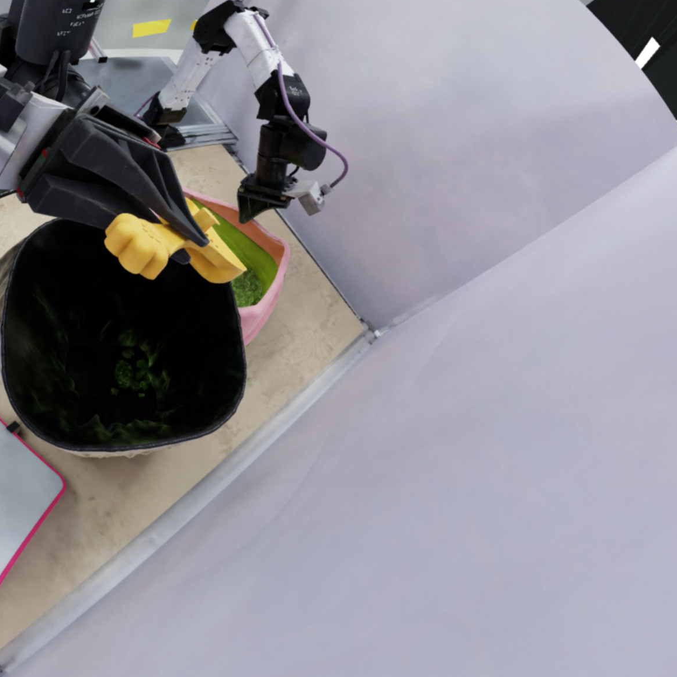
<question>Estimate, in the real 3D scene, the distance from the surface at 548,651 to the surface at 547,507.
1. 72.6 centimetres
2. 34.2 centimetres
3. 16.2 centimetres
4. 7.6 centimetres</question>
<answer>4.</answer>
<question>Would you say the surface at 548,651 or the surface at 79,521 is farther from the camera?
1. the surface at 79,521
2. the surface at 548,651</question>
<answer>1.</answer>
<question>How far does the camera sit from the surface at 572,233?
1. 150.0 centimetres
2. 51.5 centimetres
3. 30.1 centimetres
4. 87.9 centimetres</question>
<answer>2.</answer>
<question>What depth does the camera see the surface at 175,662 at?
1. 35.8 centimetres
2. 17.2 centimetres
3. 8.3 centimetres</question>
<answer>2.</answer>
